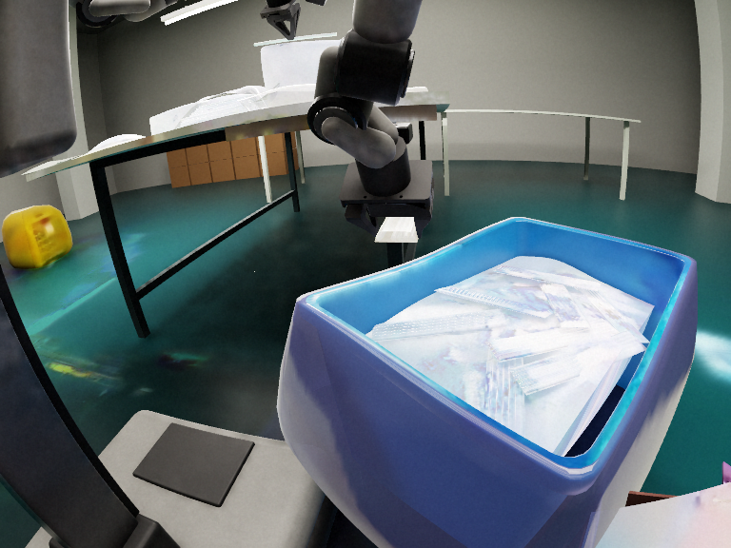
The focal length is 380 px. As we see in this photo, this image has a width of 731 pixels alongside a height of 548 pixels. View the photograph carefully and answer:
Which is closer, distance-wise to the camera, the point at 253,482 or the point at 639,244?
the point at 253,482

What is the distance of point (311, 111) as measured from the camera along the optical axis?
326mm

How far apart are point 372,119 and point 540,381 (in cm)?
37.2

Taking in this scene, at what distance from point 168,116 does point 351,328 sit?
1151 millimetres

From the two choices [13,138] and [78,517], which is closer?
[13,138]

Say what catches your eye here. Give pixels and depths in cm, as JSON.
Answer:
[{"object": "large bin", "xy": [337, 413], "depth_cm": 45.3}, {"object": "white ribbed pack", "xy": [395, 332], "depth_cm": 61.3}]

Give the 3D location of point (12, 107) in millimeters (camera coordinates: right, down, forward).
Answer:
(-304, -144, 202)

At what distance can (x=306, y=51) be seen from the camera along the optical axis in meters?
0.699

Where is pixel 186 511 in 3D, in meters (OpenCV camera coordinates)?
(-0.286, 0.379, 0.474)

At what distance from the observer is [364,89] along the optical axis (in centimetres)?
29.2

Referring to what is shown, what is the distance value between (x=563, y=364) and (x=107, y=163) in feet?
4.670

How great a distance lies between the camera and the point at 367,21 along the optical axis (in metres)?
0.253

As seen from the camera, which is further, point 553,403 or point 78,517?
point 553,403

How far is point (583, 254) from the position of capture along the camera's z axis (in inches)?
29.71

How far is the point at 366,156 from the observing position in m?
0.352

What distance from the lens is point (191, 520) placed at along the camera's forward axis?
45.8 cm

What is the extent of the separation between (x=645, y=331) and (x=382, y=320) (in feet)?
1.902

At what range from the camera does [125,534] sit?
13.26 inches
